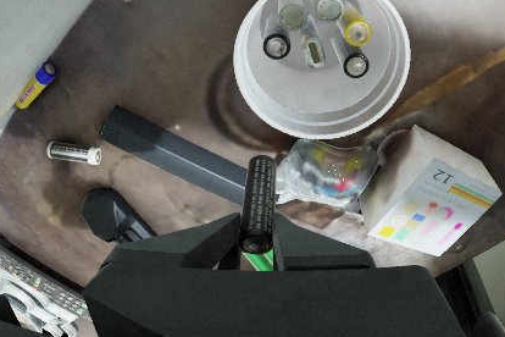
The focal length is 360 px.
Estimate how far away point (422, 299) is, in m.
0.055
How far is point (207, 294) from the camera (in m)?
0.060
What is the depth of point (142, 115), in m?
0.254
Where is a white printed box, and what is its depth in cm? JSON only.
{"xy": [420, 210], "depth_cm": 24.8}
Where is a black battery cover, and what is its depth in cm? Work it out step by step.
Location: (216, 171)
Endpoints: (168, 172), (184, 139)
Size in the image = √((184 - 168)² + (172 - 139)²) = 37 px
Real size ≈ 2.9 cm
Depth = focal length · real size / size in the image = 360 · 2.9 / 37 = 28.2 cm
